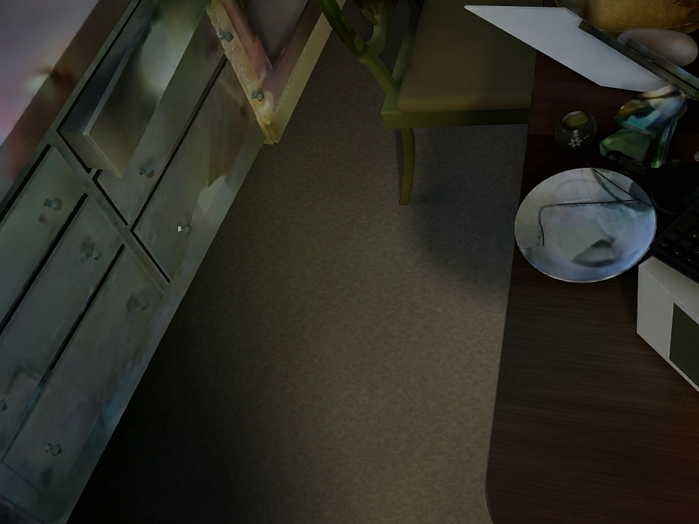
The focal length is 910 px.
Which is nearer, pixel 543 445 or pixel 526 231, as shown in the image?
pixel 543 445

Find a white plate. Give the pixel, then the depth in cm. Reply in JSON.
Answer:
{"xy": [608, 238], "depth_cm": 145.3}

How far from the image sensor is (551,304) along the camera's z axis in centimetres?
141.9

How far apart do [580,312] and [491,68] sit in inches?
35.01

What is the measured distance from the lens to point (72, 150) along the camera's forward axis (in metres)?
2.016

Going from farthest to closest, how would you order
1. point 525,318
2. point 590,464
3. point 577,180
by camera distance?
point 577,180
point 525,318
point 590,464

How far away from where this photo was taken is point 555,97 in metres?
1.654

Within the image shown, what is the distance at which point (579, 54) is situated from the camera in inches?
64.49

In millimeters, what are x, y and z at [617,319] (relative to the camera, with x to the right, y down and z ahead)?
(406, 87, 1378)

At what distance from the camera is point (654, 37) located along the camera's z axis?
1578 mm

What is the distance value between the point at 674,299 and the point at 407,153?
1.300 m

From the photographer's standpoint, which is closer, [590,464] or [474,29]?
[590,464]

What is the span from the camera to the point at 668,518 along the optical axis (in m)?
1.200

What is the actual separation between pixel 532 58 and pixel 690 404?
42.00 inches

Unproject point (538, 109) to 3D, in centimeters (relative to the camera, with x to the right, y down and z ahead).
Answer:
(34.3, -27.6, 164.7)

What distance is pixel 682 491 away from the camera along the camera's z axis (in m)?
1.215

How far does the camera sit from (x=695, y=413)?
126.9 cm

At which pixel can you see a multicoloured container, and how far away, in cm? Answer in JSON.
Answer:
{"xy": [671, 124], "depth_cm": 153.3}

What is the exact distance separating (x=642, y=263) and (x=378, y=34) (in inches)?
45.56

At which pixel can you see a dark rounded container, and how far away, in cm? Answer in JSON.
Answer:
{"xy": [583, 129], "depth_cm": 152.8}
